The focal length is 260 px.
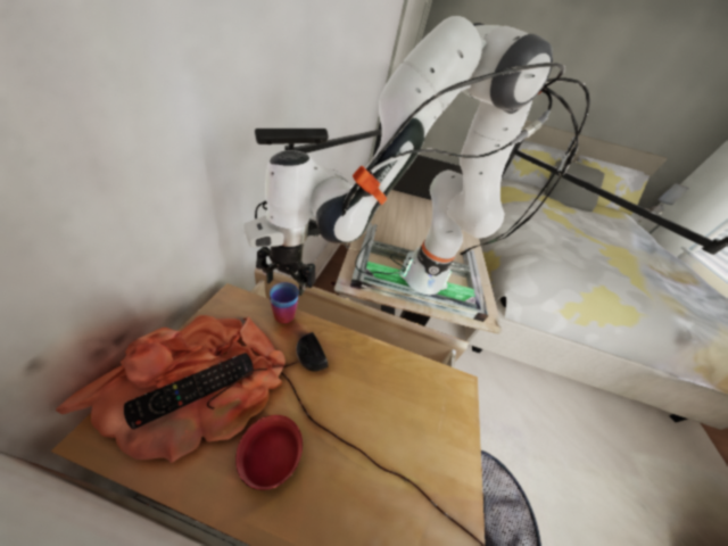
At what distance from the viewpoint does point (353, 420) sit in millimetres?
604

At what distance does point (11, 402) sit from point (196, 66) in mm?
684

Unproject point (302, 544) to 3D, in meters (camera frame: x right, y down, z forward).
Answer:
(-0.106, 0.465, 0.447)

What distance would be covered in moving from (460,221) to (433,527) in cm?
67.4

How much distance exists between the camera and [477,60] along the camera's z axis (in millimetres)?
437

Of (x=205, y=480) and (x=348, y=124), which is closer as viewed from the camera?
(x=205, y=480)

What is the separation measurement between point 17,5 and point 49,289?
37.7 centimetres

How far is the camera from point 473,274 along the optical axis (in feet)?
3.54

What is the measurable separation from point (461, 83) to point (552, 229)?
6.285 feet

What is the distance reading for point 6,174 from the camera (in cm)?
33.9

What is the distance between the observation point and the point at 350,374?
68.2 centimetres

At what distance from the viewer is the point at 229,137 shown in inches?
26.57

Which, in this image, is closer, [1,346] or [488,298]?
[1,346]

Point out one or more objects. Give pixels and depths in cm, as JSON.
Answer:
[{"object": "blue cup", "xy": [284, 295], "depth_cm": 75.9}, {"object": "red bowl", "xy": [270, 446], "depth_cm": 53.1}]

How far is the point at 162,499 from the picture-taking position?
453mm

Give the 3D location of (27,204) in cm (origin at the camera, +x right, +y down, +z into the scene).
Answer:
(-47.4, -9.7, 36.8)

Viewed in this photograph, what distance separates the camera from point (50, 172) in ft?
1.24

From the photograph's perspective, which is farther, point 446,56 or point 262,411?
point 262,411
